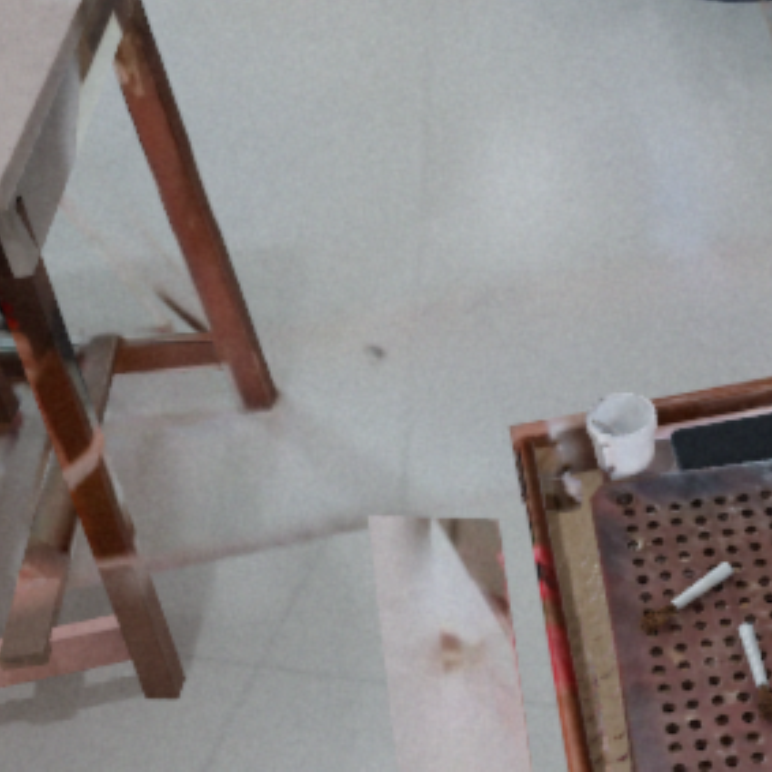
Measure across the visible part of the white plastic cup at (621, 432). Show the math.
Physical size ≈ 5.7 cm
Endpoints: (621, 393), (621, 474)
Size in pixels = 474 - 393 = 81 px
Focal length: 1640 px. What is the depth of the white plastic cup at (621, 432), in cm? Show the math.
Distance from the camera = focal length · physical size / size in pixels = 1640 · 5.7 / 81 = 115.4 cm
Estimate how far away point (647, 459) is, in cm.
110.2
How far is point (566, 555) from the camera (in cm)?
108.5
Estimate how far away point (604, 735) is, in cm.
95.9
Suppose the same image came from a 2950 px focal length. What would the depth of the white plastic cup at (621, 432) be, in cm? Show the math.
Distance from the camera = focal length · physical size / size in pixels = 2950 · 5.7 / 81 = 207.6 cm
